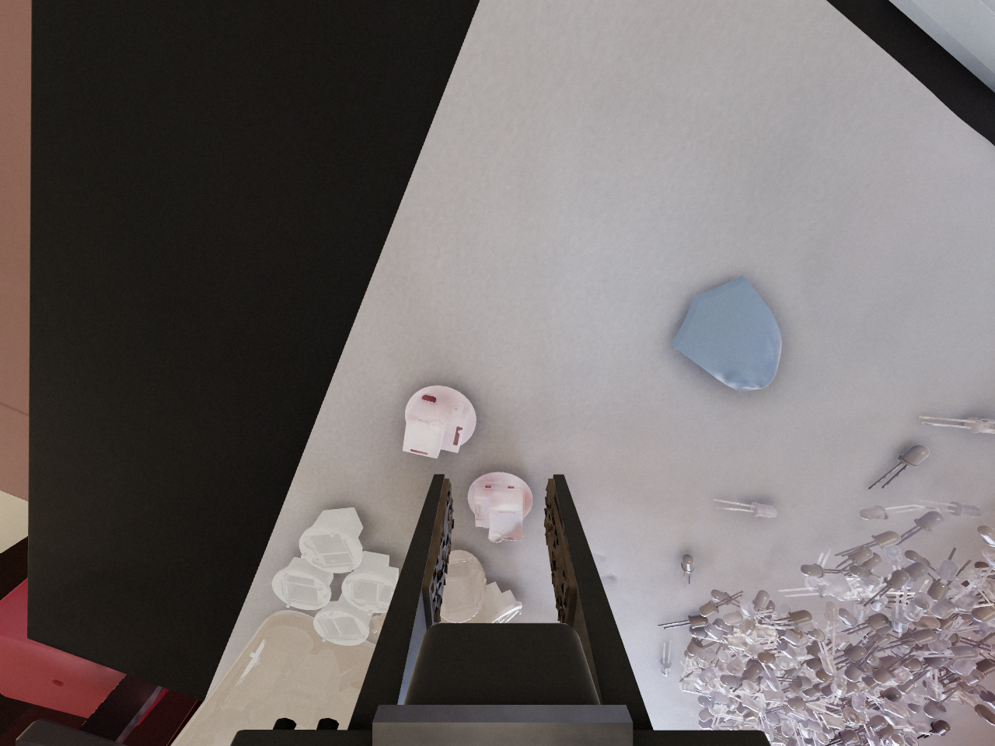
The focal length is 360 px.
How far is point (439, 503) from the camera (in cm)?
12.5
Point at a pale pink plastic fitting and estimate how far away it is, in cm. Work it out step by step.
Pixel: (492, 500)
Edges: (500, 472), (500, 541)
Apparent size = 541 − 472 = 69 px
Real size ≈ 2.9 cm
Depth = focal length × real size / apparent size = 360 × 2.9 / 69 = 15.1 cm
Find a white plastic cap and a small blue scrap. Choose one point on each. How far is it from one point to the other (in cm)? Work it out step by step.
White plastic cap: pixel (297, 579), depth ≈ 18.1 cm
Small blue scrap: pixel (741, 359), depth ≈ 12.3 cm
Difference across the image ≈ 21.4 cm
Depth difference = 18.1 − 12.3 = 5.8 cm
Straight-line distance = √(difference across the image² + depth difference²) = √(21.4² + 5.8²) = 22.2 cm
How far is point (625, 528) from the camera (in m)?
0.17
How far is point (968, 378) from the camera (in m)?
0.13
